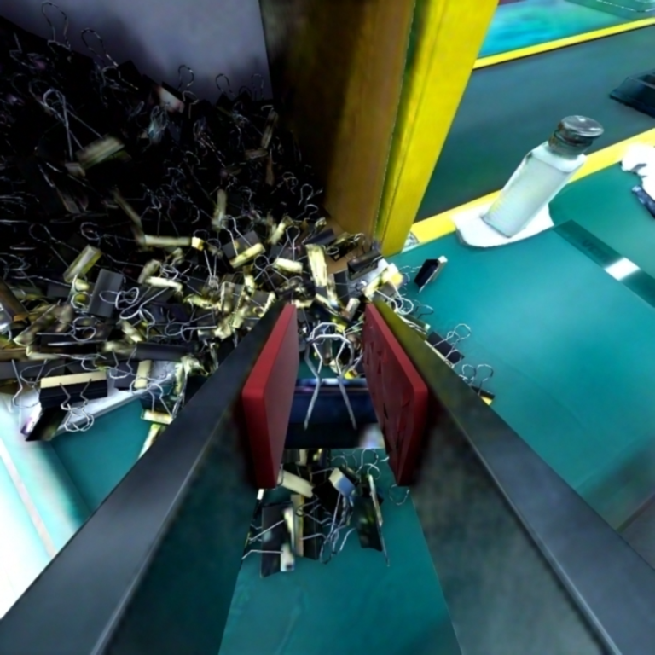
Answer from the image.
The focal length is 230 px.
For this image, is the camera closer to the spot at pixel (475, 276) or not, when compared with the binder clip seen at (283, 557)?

no

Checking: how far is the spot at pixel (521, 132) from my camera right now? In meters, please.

around 0.493 m

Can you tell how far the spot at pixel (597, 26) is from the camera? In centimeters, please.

around 77.6 cm

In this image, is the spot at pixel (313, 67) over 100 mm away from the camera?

yes

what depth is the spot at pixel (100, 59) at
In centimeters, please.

around 24.1 cm

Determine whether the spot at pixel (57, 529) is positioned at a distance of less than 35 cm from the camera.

yes

